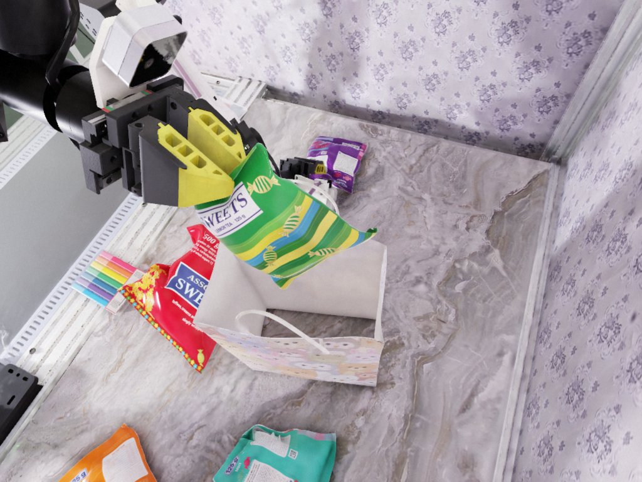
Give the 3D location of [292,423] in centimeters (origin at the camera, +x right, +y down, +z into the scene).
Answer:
(-4.5, 28.7, 62.0)

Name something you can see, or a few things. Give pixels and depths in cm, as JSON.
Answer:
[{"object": "green snack bag", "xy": [281, 212], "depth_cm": 30.4}, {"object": "paper bag", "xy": [225, 308], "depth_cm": 51.7}]

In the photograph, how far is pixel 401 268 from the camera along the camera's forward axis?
73.5cm

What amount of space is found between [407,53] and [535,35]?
23.3 centimetres

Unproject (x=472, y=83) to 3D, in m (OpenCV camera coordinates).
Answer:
(0.310, -0.321, 0.809)

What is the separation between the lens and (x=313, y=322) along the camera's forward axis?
70.0 cm

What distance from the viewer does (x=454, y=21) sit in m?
0.72

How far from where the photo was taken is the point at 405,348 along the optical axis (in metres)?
0.66

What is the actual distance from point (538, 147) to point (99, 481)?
102.0 centimetres

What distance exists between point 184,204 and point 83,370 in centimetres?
57.8

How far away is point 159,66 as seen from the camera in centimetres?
26.8

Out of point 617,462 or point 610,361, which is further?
point 610,361

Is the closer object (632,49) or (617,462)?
(617,462)

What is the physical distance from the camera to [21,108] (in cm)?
31.1

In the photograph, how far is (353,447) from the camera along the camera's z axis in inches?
23.44

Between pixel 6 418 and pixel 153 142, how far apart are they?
2.139 feet

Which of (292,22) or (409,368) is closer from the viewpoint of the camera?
(409,368)

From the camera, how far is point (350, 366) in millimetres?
521
